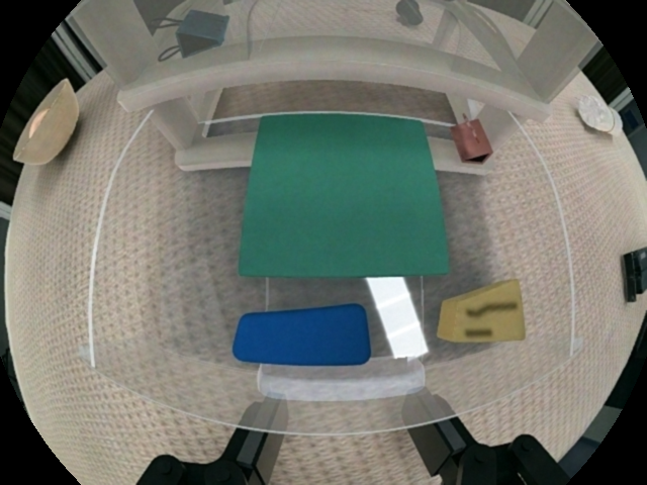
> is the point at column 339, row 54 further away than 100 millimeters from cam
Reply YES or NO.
NO
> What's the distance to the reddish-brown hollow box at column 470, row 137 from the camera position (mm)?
~115 millimeters
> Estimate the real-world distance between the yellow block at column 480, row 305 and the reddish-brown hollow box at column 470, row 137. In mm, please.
~99 millimeters
